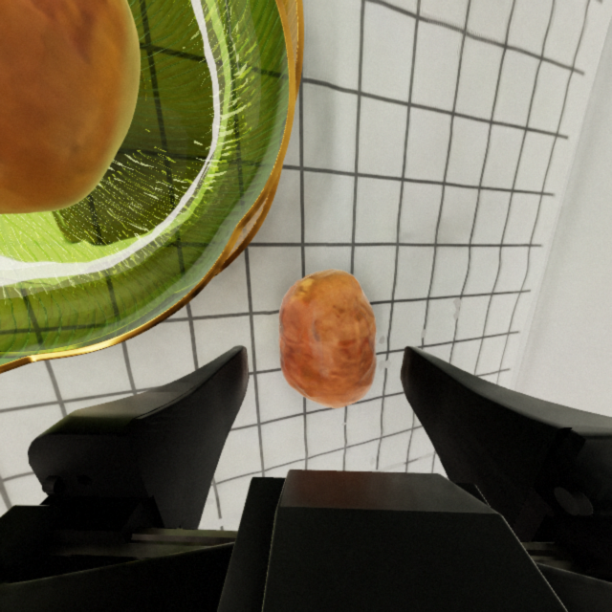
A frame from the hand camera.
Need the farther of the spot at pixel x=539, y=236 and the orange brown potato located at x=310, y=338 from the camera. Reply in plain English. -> Of the spot at pixel x=539, y=236 and the orange brown potato located at x=310, y=338, the one farther from the camera is the spot at pixel x=539, y=236.
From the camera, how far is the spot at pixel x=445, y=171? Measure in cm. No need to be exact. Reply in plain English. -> In camera coordinates, the spot at pixel x=445, y=171 has a depth of 16cm.
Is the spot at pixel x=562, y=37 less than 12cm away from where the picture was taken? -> no
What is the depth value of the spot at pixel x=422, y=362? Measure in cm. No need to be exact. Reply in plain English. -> The distance from the camera to the spot at pixel x=422, y=362 is 9cm.
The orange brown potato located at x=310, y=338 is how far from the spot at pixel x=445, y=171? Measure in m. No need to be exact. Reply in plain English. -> As the crow flies, the spot at pixel x=445, y=171 to the orange brown potato located at x=310, y=338 is 0.17m.
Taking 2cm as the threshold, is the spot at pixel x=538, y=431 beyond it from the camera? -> yes
